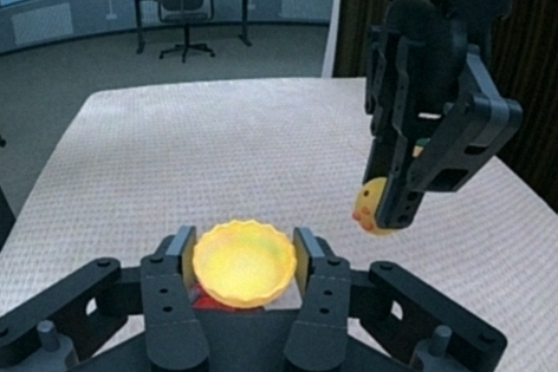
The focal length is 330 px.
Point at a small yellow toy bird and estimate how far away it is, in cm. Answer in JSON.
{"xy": [369, 208], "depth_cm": 18.0}
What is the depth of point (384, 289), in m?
0.093
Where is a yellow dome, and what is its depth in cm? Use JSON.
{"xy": [246, 278], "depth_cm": 15.2}
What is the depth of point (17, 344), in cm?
5.9
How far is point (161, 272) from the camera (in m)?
0.102
